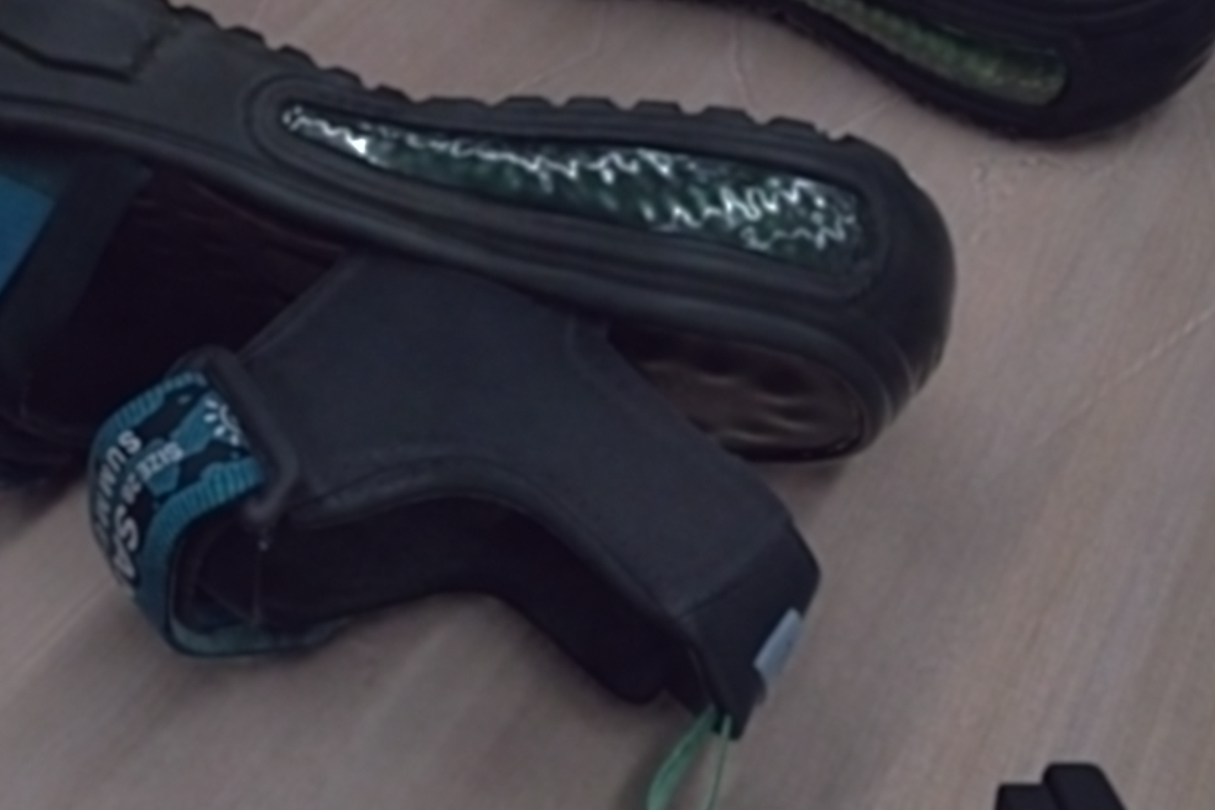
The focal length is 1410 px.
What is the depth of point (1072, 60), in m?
0.274
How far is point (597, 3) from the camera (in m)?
0.321
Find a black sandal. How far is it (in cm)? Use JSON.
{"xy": [298, 243], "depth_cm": 20.5}
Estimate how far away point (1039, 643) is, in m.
0.214
